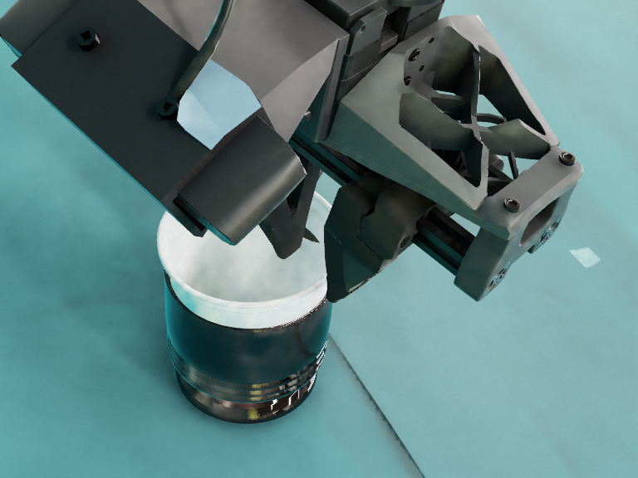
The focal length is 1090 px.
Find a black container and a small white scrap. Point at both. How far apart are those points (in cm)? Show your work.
Black container: at (241, 374), depth ≈ 45.9 cm
Small white scrap: at (586, 260), depth ≈ 58.3 cm
Difference in the image plane ≈ 18.1 cm
Depth difference = 58.3 - 45.9 = 12.4 cm
Total distance = sqrt(difference in the image plane^2 + depth difference^2) = sqrt(18.1^2 + 12.4^2) = 21.9 cm
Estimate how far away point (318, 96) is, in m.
0.317
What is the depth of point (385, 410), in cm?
49.9
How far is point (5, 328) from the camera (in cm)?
52.0
